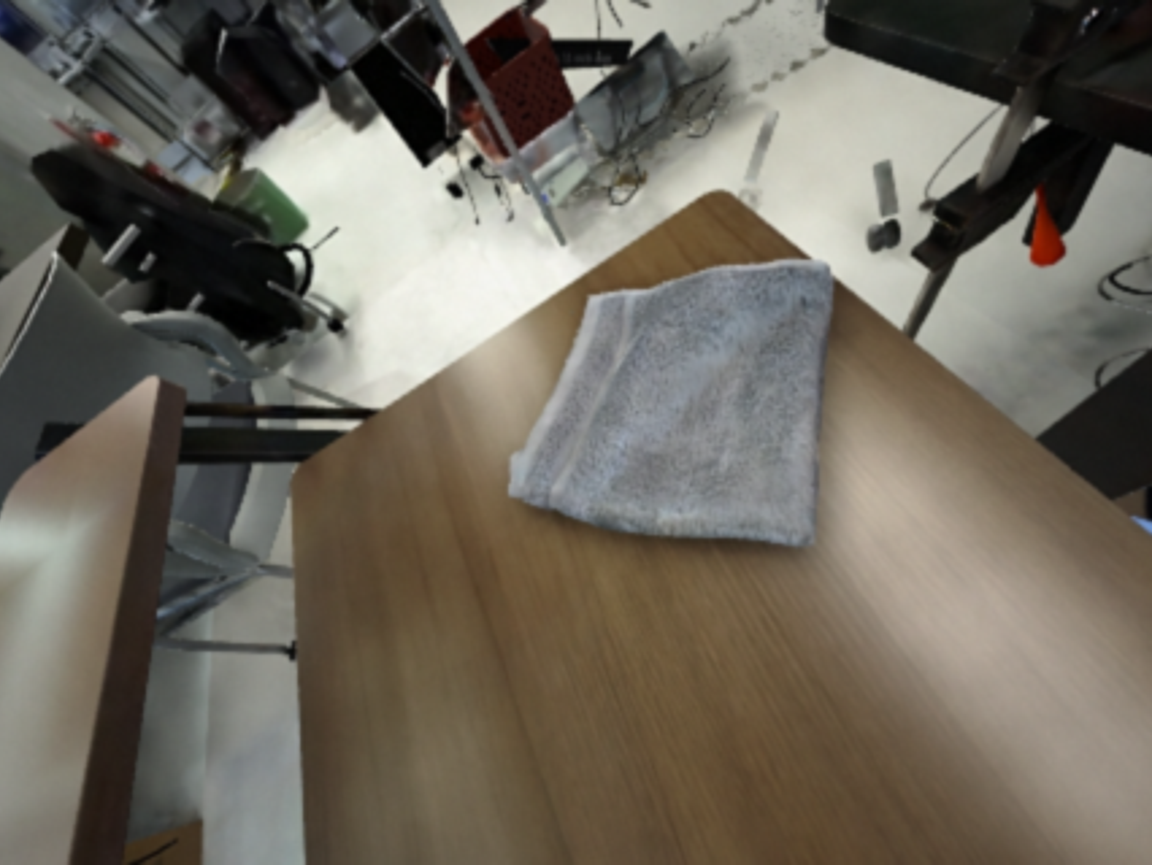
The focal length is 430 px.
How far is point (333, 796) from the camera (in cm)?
25.6
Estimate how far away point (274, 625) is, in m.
1.27
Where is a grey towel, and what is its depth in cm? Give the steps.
Pixel: (720, 433)
Endpoints: (557, 385), (821, 404)
Span in pixels = √((821 − 557)² + (404 − 385)²) = 265 px
Real span ≈ 16.2 cm
Distance from the camera = focal length × real span ÷ span in pixels = 430 × 16.2 ÷ 265 = 26.3 cm
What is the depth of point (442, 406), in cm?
35.4
